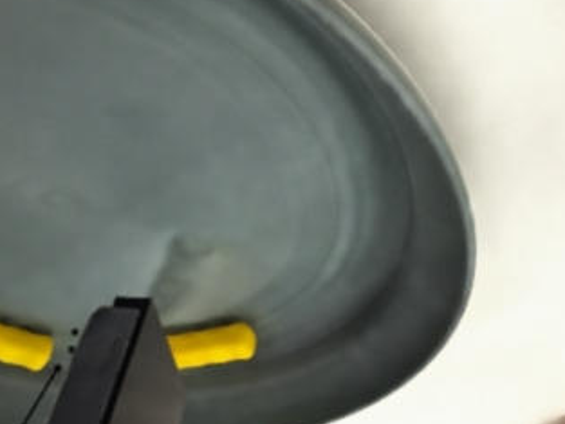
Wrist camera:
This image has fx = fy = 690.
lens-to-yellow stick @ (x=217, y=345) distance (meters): 0.267
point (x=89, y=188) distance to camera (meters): 0.220
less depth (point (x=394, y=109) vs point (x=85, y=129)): point (x=394, y=109)
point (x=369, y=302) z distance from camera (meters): 0.250
